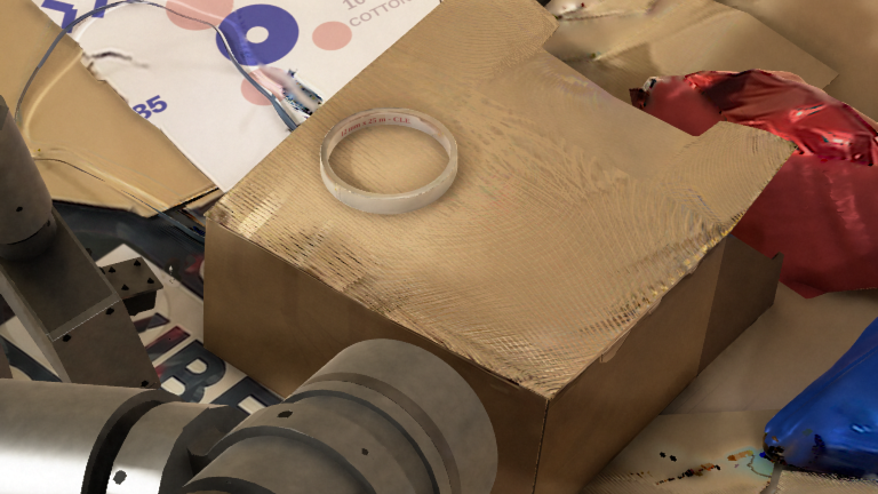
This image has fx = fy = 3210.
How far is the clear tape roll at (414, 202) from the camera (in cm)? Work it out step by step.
True size ≈ 8.4 cm
Edges: (320, 160), (457, 160)
Size in the image = 457 - 320 = 137 px
Depth = focal length · true size / size in the image = 3210 · 8.4 / 137 = 196.8 cm
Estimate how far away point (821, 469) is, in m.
1.98
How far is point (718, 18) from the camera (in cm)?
226.6
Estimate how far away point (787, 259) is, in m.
2.12
